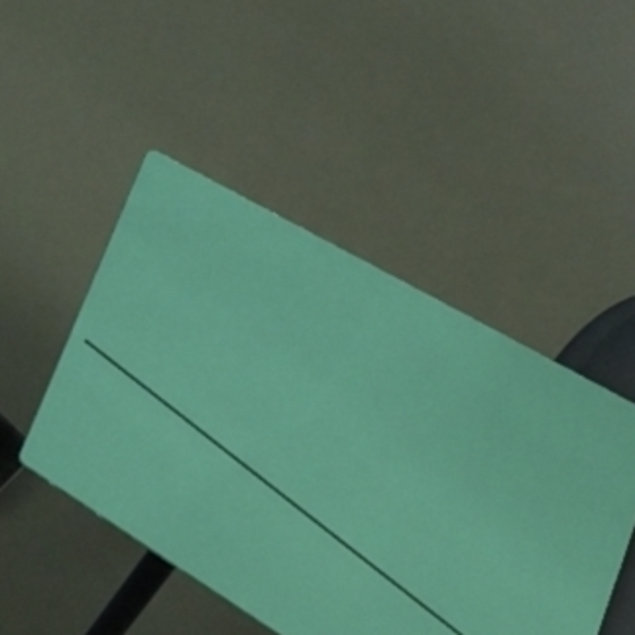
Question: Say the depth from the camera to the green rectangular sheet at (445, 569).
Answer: Maybe 10.9 ft.

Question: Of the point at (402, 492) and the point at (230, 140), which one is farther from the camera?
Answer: I think the point at (230, 140).

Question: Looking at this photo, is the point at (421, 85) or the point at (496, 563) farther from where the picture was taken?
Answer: Farther: the point at (421, 85)

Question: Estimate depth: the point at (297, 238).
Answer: The depth is 11.1 ft.

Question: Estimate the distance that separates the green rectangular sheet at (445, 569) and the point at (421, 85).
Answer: They're about 2.9 ft apart.

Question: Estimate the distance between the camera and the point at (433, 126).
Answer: Somewhere near 13.5 ft.

